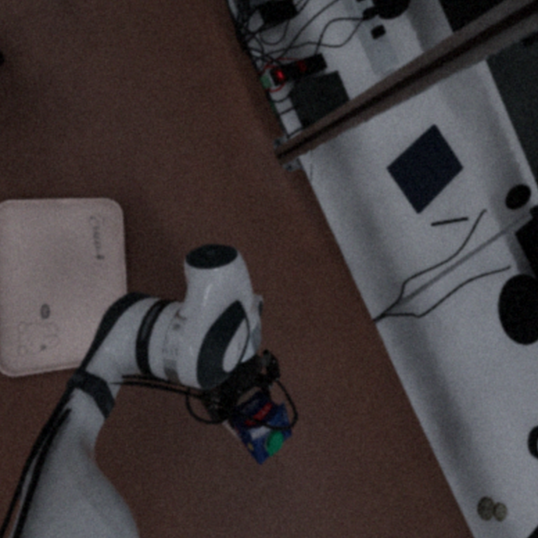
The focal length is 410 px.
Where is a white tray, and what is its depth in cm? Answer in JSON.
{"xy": [60, 257], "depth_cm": 75.6}
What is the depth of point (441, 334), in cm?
106.6
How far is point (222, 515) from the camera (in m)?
0.82
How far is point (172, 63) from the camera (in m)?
0.87
